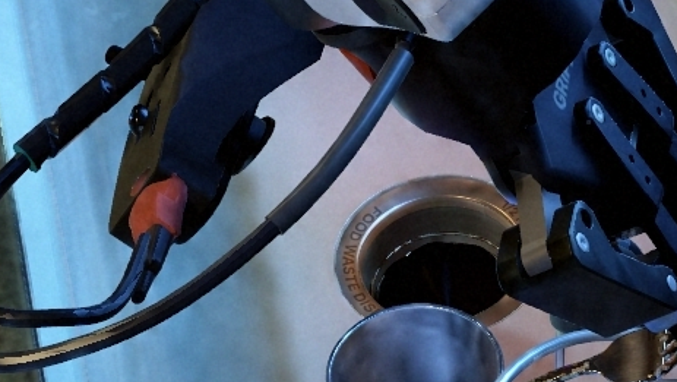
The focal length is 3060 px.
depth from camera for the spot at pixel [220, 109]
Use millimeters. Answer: 888 mm
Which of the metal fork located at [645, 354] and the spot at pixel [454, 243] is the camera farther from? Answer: the spot at pixel [454, 243]
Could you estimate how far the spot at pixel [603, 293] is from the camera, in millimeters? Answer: 898 mm
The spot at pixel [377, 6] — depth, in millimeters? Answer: 837 mm
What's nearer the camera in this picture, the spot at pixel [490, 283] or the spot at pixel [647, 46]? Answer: the spot at pixel [647, 46]
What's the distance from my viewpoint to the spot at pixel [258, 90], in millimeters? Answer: 894 mm
